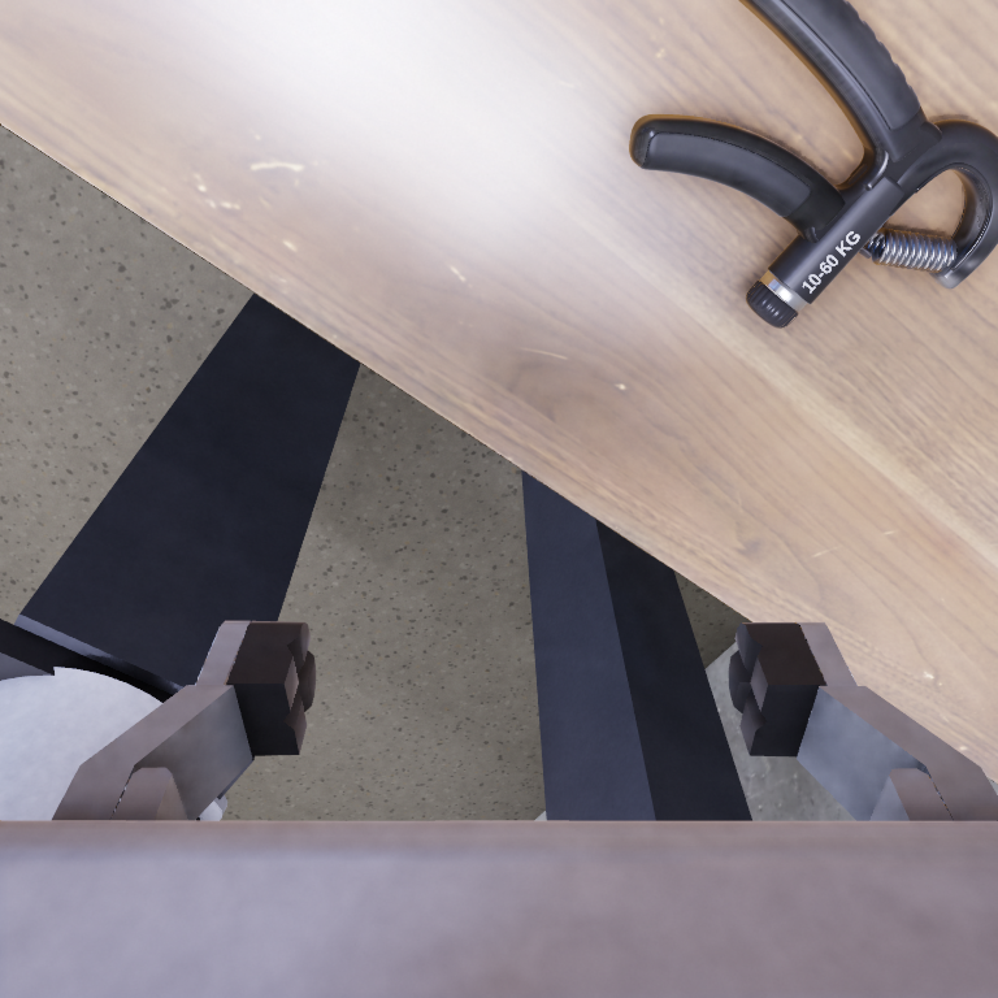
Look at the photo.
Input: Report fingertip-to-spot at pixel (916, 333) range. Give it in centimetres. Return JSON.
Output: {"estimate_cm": 30}
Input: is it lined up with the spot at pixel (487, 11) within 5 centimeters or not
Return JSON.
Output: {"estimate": false}
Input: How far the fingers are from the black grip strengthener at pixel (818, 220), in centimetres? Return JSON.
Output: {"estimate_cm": 25}
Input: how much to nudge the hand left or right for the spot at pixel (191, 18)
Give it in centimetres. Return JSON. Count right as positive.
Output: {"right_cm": -12}
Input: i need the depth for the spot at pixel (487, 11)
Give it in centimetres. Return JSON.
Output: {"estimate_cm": 29}
